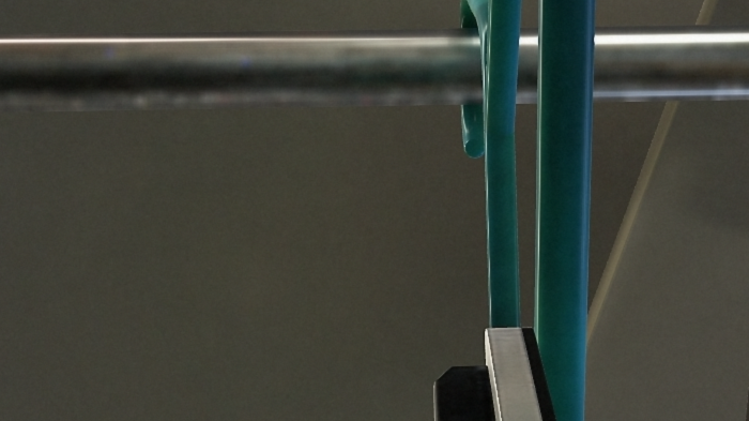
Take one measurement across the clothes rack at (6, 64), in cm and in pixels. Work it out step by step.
Real size ≈ 2.5 cm
Edge pixels: (194, 32), (195, 109)
Size in the image = √((195 - 194)² + (109 - 32)²) = 77 px
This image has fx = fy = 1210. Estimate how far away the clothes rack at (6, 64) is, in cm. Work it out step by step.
Distance from the camera = focal length × real size / size in the image = 1210 × 2.5 / 77 = 39.3 cm
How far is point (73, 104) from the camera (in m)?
0.392
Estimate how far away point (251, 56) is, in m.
0.389
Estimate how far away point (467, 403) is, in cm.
14.8
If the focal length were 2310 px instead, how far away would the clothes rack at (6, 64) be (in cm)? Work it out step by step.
Distance from the camera = focal length × real size / size in the image = 2310 × 2.5 / 77 = 75.0 cm
